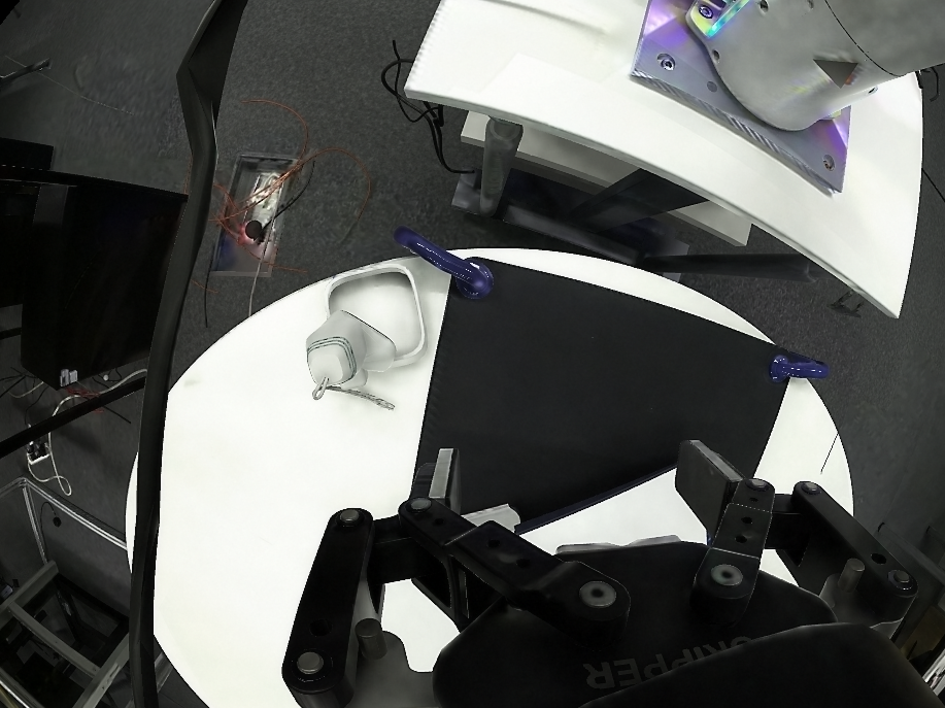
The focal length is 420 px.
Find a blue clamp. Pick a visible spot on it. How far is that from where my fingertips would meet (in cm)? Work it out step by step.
Where the fingertips would meet: at (569, 453), depth ≈ 16.8 cm
Blue clamp: at (475, 271), depth ≈ 32.4 cm
Forward = object depth - fingertip depth = 32.4 - 16.8 = 15.6 cm
Right of the fingertips ≈ -4.4 cm
Down from the fingertips ≈ -12.1 cm
Distance = √(forward² + right² + down²) = √(15.6² + (-4.4)² + (-12.1)²) = 20.2 cm
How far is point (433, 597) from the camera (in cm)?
10.5
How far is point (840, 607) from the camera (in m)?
0.07
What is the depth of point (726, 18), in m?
0.21
